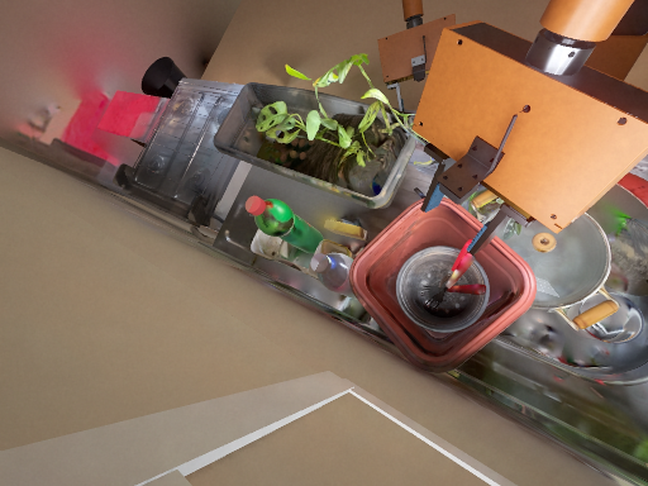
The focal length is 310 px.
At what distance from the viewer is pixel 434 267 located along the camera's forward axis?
64.7 centimetres

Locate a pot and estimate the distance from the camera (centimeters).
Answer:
(587, 319), 53.8 centimeters

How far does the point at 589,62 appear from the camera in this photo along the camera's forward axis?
682 mm

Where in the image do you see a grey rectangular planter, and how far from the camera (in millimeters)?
[267,117], 587 millimeters

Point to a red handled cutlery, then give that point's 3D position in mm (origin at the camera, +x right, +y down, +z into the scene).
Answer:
(465,266), at (243, 40, 535)

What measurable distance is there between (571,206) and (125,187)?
4.571 feet

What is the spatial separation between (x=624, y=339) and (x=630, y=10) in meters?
0.597

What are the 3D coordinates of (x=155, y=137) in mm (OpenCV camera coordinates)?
(-679, -425, 1250)

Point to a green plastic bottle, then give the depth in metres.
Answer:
[308, 241], 0.723 metres

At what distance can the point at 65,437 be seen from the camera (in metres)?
0.085

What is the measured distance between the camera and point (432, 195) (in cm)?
33.6

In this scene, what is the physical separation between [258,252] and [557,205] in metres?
0.695

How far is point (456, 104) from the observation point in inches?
10.10

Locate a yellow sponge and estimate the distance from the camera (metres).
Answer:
(329, 224), 0.728 metres

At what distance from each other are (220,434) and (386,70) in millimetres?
764

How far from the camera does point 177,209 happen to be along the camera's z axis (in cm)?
106.2

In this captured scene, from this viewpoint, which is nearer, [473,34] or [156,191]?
[473,34]

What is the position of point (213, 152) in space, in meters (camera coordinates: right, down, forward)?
(-0.387, -0.317, 1.087)

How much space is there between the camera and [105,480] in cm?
7.8

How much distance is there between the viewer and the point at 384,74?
70.3 centimetres

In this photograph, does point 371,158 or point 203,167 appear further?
point 203,167

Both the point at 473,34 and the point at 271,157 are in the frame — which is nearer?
the point at 473,34
